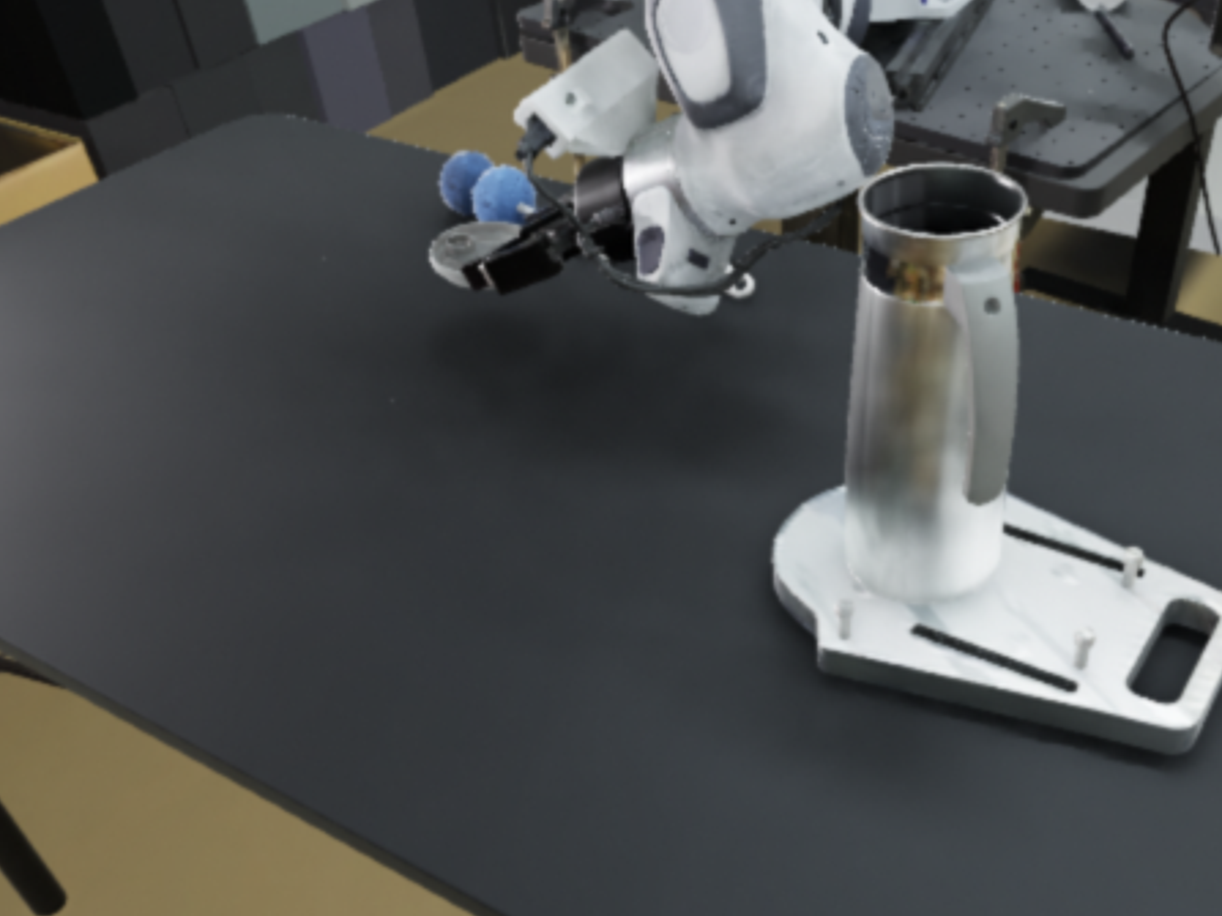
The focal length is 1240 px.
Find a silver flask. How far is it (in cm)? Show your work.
Location: (955, 490)
Edge pixels: (922, 603), (945, 164)
Size in the image = √((945 − 922)² + (603 − 164)²) = 440 px
Physical size ≈ 24.2 cm
Distance = focal length × physical size / size in the image = 1240 × 24.2 / 440 = 68.2 cm
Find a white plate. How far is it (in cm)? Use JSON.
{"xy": [1021, 632], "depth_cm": 71.2}
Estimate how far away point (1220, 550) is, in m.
0.795
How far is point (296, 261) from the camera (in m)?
1.127
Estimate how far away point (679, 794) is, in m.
0.662
